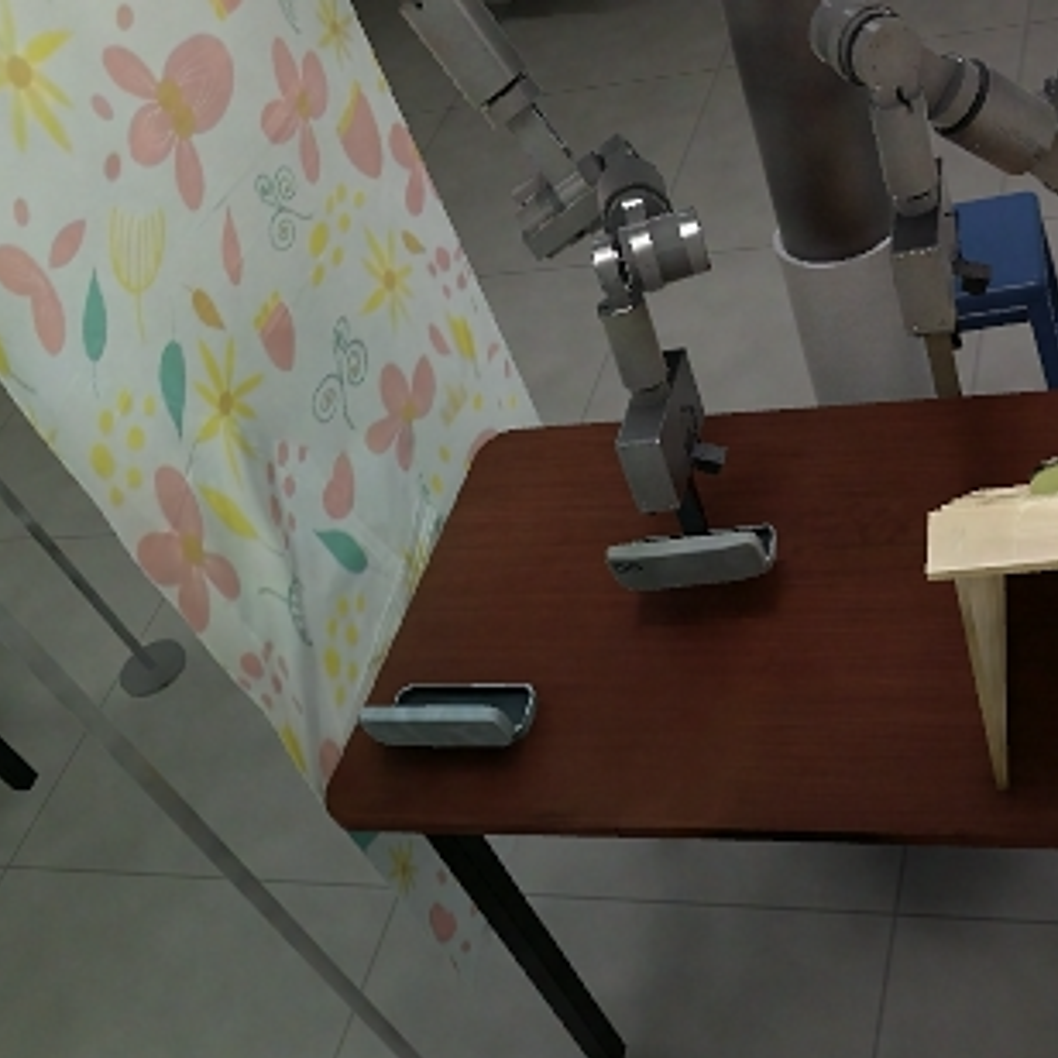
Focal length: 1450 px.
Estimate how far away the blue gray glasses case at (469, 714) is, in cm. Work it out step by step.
True span ≈ 17.6 cm
Endpoints: (361, 714), (535, 714)
Apparent span = 535 − 361 = 174 px
Distance = focal length × true span / apparent span = 1450 × 17.6 / 174 = 146.7 cm
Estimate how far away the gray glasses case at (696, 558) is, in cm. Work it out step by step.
True span ≈ 17.8 cm
Endpoints: (608, 568), (776, 550)
Apparent span = √((776 − 608)² + (568 − 550)²) = 169 px
Distance = focal length × true span / apparent span = 1450 × 17.8 / 169 = 152.7 cm
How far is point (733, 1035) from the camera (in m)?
2.05
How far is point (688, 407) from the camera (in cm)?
145.5
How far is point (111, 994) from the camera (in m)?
2.40
